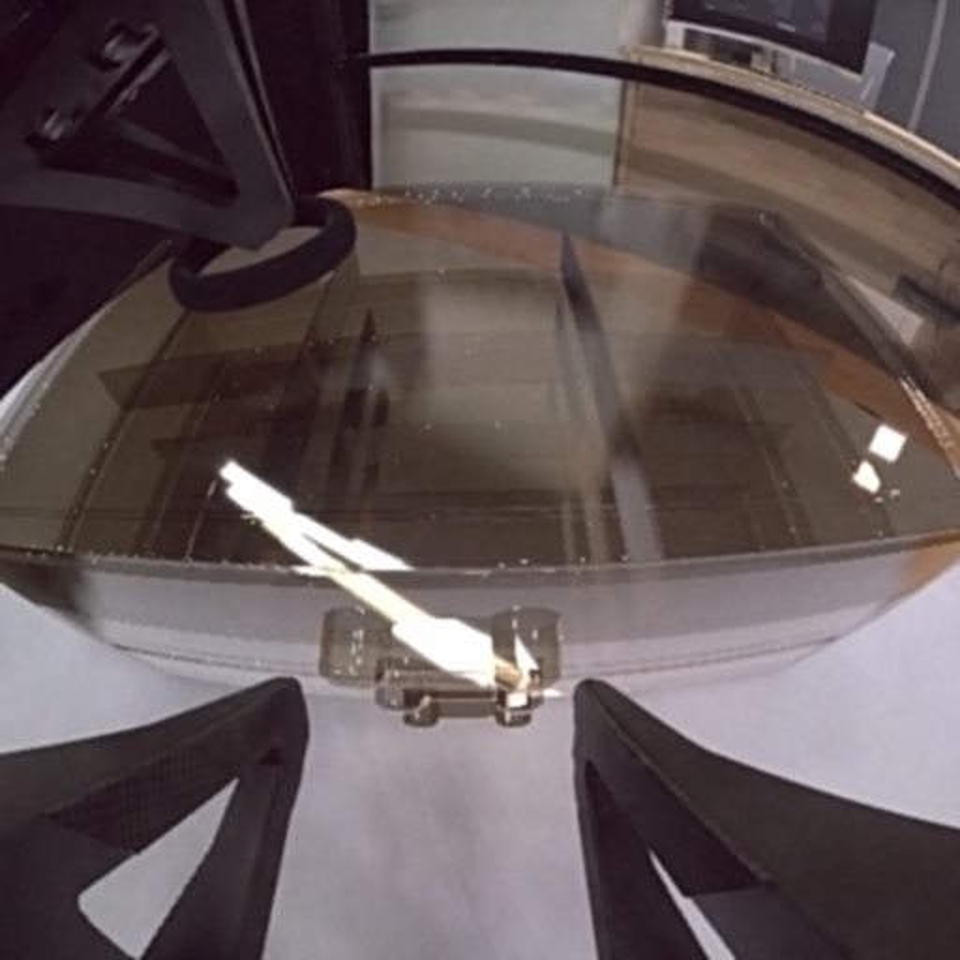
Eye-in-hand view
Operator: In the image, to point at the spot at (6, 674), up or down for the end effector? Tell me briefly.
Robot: Down, in its own frame.
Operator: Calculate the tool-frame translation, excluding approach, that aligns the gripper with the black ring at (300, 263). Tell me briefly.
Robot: Shift 2.7 cm to the left and 8.2 cm up.
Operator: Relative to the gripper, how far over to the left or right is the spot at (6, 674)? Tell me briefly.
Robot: About 21.4 cm to the left.
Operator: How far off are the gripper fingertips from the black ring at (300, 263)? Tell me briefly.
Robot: It measures 8.9 cm.
